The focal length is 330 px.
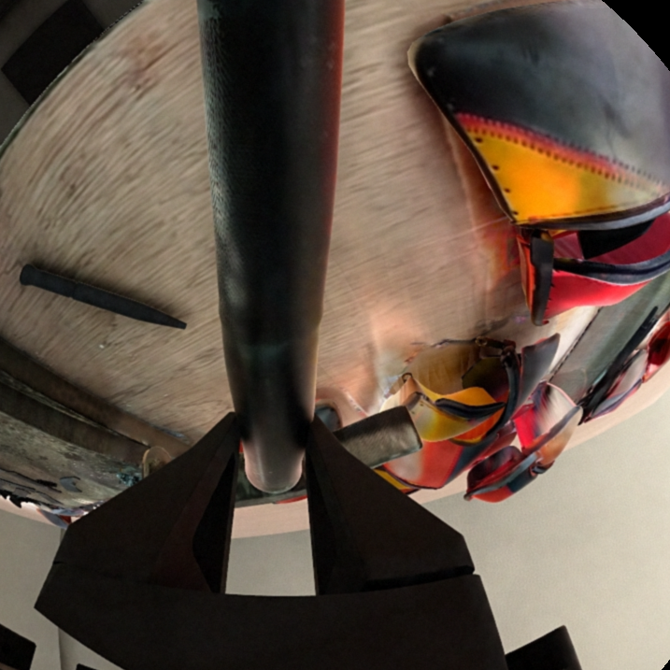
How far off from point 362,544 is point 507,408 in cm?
15.1

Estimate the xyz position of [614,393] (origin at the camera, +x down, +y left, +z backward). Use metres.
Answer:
(0.054, -0.314, -0.273)

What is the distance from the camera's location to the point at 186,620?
1.12 inches

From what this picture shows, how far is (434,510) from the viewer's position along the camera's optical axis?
1.01 meters

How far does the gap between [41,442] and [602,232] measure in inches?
11.39

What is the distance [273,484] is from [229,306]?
0.307 feet

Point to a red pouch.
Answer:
[511,477]

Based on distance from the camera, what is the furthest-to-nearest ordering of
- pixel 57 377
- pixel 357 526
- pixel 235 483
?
pixel 57 377 → pixel 235 483 → pixel 357 526

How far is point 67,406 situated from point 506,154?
231 mm

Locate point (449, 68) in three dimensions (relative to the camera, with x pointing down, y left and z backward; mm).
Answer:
(-69, -32, -64)

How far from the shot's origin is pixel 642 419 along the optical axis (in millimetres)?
855

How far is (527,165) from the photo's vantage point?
0.234ft

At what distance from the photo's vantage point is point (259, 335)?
62 millimetres

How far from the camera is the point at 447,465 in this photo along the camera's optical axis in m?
0.24

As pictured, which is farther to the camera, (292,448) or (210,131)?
(292,448)

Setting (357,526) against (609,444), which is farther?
(609,444)

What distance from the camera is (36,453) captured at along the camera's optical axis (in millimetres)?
148

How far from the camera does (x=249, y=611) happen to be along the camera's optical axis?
31 mm
